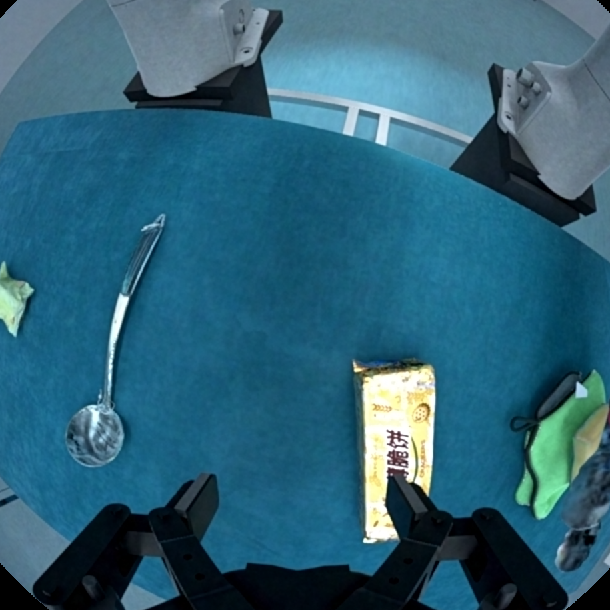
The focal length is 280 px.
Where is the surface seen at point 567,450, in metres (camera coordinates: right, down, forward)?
(0.297, 0.172, 0.193)

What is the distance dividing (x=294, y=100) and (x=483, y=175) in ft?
2.892

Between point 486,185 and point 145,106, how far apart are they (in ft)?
1.582

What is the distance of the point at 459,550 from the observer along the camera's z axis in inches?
2.56

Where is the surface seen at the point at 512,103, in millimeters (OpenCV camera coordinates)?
(273, -259, 231)

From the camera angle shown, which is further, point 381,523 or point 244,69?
point 244,69

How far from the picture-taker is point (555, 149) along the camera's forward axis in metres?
0.191

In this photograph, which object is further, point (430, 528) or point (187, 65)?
point (187, 65)

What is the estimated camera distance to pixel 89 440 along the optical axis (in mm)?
219

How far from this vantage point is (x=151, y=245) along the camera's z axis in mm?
243

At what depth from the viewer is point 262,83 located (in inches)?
13.80

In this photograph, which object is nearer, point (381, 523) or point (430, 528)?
point (430, 528)

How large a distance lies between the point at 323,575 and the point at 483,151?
0.484 m

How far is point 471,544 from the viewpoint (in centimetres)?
6.4

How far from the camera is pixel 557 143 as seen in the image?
0.183 metres

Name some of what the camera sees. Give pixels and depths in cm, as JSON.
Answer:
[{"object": "silver ladle", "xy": [96, 434], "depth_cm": 22.7}, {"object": "green pouch", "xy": [543, 472], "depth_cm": 20.4}]

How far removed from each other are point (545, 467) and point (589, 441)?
0.239 ft

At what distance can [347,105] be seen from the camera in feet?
2.833
